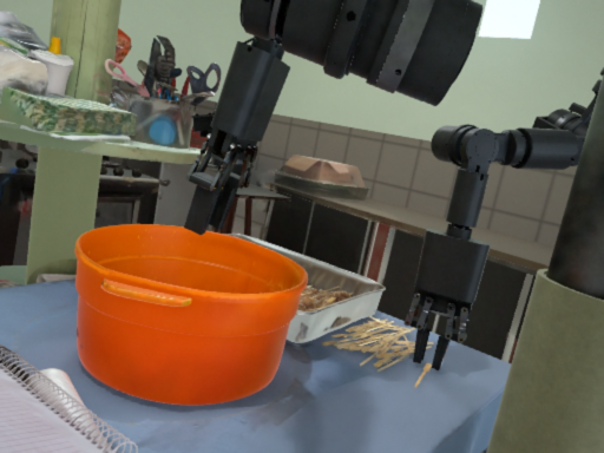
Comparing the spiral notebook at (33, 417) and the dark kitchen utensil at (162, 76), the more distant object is the dark kitchen utensil.
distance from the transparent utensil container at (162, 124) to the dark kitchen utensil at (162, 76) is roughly nine centimetres
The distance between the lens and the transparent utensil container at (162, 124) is ninety-six centimetres.
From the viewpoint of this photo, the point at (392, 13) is thirty centimetres away.
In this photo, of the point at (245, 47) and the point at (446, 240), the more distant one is the point at (446, 240).
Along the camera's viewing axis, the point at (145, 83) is ninety-seven centimetres out.
